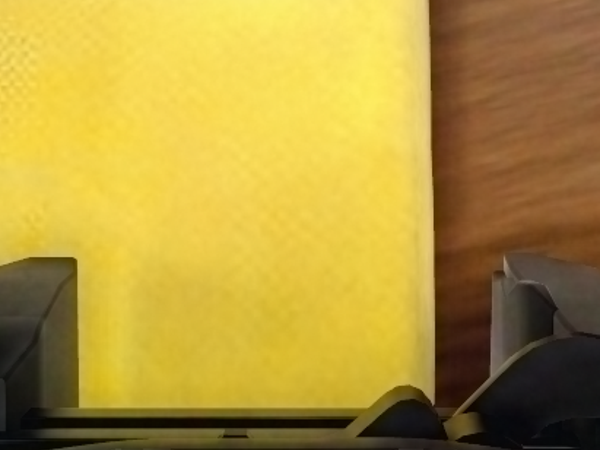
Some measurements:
planar fingertip move to the spot at (56, 76) (metres) ... left: 0.031, then up: 0.035
TCP correction for the spot at (311, 389) (metres) ... right: 0.004, then down: 0.006
depth of the spot at (311, 389) (metres) ... 0.172
the spot at (56, 76) depth along approach from the jaw tips (metres) ... 0.011
